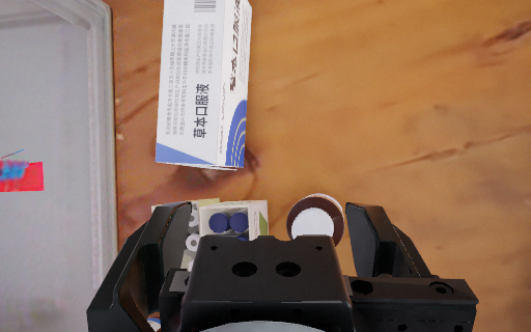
Measured at the fingertips, my distance to the white box at column 213, row 110 is 0.135 m.
Measured along the approach axis, the fingertips are short of the point at column 220, row 1 by 0.160 m.
As far as I can tell, the point at column 169, row 65 is 0.319 m from the camera.
Compared with the fingertips, the point at column 183, row 20 sits off to the side by 0.061 m left.
The side-to-side move that centers the gripper on the point at column 220, row 1 is 0.033 m left.
To center the point at column 169, row 65 on the tool axis, the gripper moves 0.071 m left and 0.039 m up.
The fingertips would draw level with the point at column 183, row 20 after a forward move of 0.160 m.
